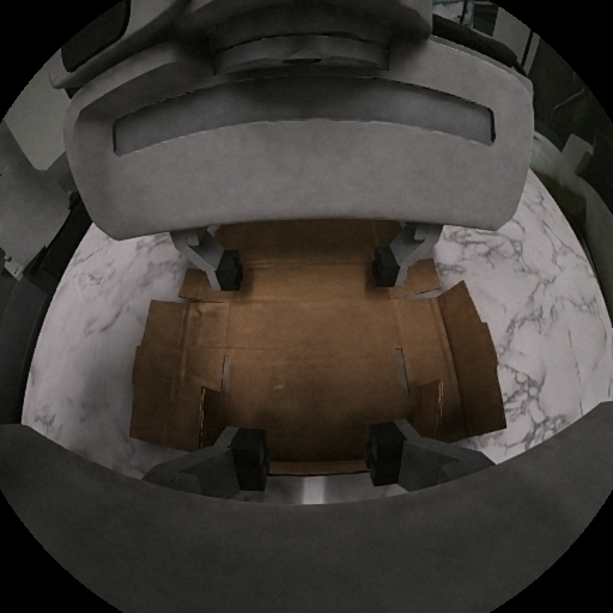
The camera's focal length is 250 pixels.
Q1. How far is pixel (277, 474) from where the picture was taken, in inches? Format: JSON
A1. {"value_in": 3.4}

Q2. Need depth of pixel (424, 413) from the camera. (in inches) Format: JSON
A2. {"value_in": 4.2}

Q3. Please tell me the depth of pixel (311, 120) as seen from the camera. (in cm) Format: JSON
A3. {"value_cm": 6.1}

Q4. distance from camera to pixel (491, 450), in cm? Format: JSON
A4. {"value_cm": 11.1}

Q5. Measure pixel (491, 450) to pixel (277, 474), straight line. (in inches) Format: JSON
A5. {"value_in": 5.5}

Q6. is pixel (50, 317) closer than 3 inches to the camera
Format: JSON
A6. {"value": false}

